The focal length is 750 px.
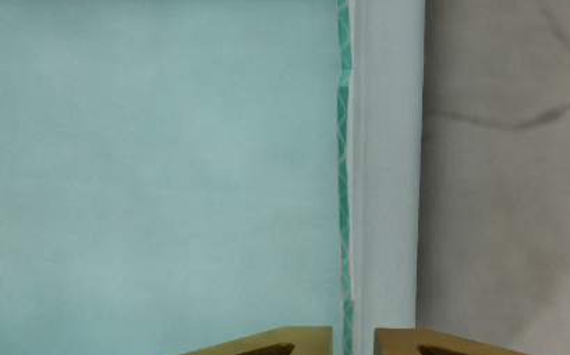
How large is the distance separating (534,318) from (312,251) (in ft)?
0.150

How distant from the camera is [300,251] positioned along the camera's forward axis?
0.506 ft

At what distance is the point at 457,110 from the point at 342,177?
0.284 feet

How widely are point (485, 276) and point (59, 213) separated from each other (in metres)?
0.094

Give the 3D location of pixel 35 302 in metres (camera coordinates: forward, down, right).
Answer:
(0.177, 0.029, -0.058)

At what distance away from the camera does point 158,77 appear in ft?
0.519

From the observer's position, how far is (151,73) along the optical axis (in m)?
0.159

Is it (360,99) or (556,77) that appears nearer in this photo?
(360,99)

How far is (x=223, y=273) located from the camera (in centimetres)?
16.1

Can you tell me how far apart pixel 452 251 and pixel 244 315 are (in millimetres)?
47

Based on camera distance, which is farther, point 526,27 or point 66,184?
point 66,184

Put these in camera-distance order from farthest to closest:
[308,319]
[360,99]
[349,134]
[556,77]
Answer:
[308,319] > [556,77] > [360,99] > [349,134]

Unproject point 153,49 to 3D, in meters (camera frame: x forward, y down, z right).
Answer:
(0.158, -0.026, -0.027)

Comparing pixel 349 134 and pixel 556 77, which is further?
pixel 556 77

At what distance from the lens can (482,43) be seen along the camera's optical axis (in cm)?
13.8

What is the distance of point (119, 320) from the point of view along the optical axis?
0.171m

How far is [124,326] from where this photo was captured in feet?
0.559

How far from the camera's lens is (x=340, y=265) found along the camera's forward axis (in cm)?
6.2

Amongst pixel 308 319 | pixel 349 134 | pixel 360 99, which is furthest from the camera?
pixel 308 319

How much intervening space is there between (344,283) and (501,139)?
8.7cm

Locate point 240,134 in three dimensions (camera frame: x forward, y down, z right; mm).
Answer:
(154, -9, -9)

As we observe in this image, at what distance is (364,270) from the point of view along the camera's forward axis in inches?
4.33
